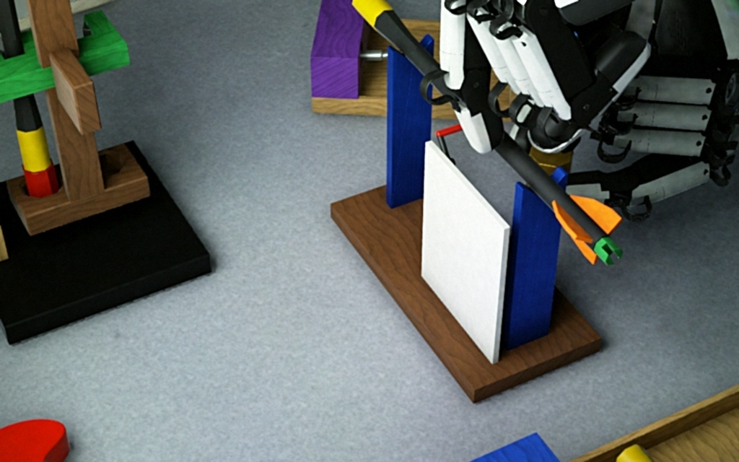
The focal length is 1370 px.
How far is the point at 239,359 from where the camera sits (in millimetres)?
798

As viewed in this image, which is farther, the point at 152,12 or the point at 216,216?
the point at 152,12

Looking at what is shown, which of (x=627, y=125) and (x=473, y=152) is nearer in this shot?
(x=627, y=125)

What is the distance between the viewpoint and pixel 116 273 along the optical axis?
0.827m

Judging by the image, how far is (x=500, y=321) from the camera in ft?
2.478

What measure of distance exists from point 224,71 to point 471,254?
0.332 m

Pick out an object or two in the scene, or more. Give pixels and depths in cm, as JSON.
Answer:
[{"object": "stand", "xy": [436, 260], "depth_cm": 80.2}, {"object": "wooden rack", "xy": [68, 88], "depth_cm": 74.2}, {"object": "arrow", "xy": [582, 211], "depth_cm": 68.7}]

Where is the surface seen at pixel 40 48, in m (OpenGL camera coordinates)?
(-0.182, 0.101, -0.754)

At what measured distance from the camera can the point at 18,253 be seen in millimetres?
841

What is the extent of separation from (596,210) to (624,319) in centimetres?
15.4

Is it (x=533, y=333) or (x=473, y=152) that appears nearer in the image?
(x=533, y=333)

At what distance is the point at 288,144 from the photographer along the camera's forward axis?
0.947 m

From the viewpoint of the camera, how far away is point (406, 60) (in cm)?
80.5

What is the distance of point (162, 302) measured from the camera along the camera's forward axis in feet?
2.733

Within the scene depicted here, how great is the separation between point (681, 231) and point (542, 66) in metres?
0.289

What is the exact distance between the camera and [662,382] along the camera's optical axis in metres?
0.784

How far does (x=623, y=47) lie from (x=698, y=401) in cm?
23.6

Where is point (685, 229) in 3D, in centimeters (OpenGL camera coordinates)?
(20.3, 0.1, -88.1)
